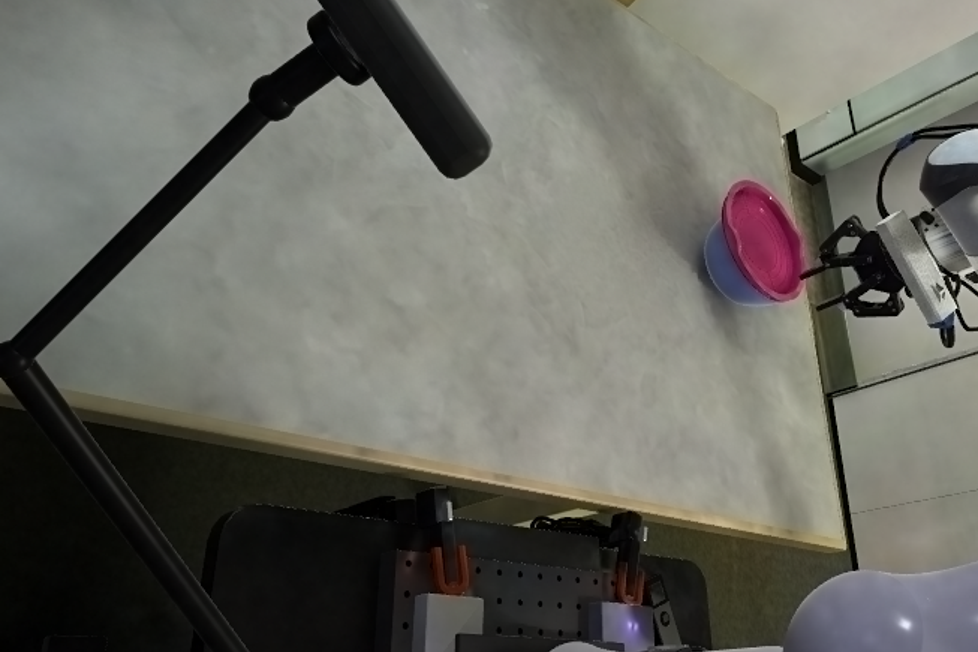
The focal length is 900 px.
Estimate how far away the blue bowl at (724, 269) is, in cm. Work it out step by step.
Physical size ≈ 11.7 cm
Edges: (707, 236), (758, 305)
Apparent size = √((758 − 707)² + (305 − 236)²) = 86 px
Distance = focal length × physical size / apparent size = 900 × 11.7 / 86 = 122.4 cm
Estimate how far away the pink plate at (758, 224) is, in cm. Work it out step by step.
Physical size ≈ 17.7 cm
Edges: (729, 188), (798, 296)
Apparent size = √((798 − 729)² + (296 − 188)²) = 128 px
Distance = focal length × physical size / apparent size = 900 × 17.7 / 128 = 124.5 cm
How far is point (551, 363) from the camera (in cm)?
98.0
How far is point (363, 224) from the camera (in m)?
0.867
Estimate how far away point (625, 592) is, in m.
0.915
